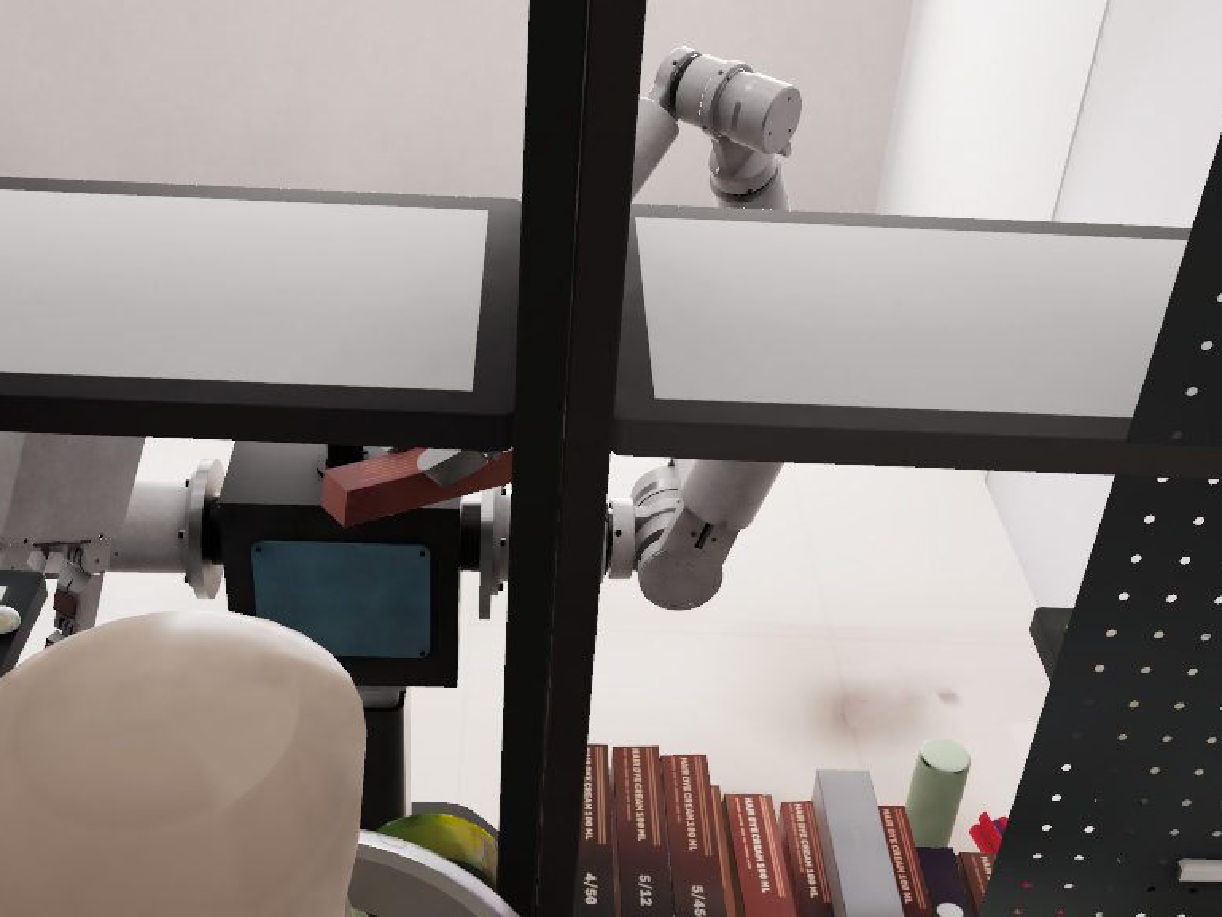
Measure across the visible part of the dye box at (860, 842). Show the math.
Actual size ≈ 5.3 cm
Endpoints: (822, 850), (886, 837)
Size in pixels = √((886 − 822)² + (850 − 837)²) = 65 px
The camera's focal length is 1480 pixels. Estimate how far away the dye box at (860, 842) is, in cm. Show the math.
Depth = focal length × actual size / size in pixels = 1480 × 5.3 / 65 = 120.7 cm
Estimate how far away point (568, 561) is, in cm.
88.2
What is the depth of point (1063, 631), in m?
1.25
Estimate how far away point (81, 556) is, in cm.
148.6
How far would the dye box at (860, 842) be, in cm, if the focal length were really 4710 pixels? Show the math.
Depth = focal length × actual size / size in pixels = 4710 × 5.3 / 65 = 384.0 cm
